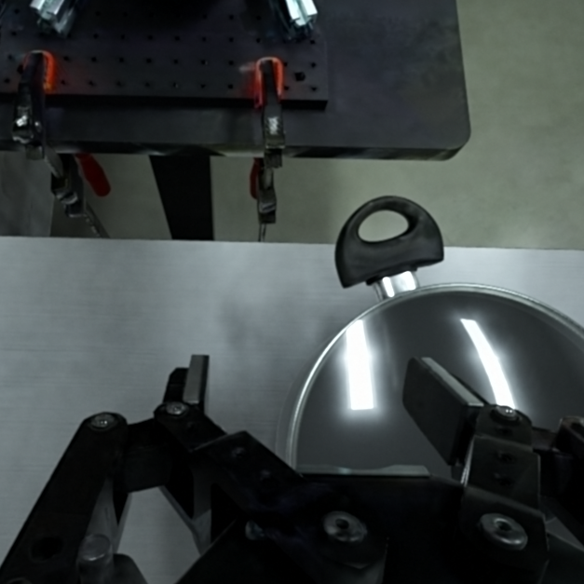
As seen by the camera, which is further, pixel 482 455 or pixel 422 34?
pixel 422 34

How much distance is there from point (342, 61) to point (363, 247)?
0.744ft

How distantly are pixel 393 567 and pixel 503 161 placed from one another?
1.792 meters

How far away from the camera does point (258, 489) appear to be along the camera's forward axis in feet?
0.249

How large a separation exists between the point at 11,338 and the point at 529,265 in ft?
1.650

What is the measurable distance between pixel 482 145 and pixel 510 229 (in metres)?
0.320

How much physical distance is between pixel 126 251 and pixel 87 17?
0.221 m

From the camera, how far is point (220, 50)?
405 mm

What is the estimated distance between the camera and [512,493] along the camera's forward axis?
84 millimetres

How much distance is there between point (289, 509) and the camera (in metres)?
0.069

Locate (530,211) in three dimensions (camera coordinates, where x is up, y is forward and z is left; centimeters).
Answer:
(26.1, 160.8, -78.6)

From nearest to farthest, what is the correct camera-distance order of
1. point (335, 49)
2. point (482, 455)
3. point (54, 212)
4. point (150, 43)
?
point (482, 455) < point (150, 43) < point (335, 49) < point (54, 212)

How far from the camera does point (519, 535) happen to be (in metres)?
0.068

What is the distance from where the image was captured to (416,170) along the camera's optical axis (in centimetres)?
158.0

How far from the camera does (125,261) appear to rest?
38.7cm

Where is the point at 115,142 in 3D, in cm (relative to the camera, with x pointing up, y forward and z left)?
(13.6, 37.7, 16.5)

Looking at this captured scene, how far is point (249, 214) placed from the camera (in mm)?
1426

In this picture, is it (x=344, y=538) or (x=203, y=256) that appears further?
(x=203, y=256)

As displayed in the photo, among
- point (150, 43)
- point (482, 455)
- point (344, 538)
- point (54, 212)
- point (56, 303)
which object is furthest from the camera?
point (54, 212)

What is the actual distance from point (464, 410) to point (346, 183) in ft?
4.759

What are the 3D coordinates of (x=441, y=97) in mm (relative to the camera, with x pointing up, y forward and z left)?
(182, 444, -134)

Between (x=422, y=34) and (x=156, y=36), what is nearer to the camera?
(x=156, y=36)

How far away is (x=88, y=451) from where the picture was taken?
0.286 ft
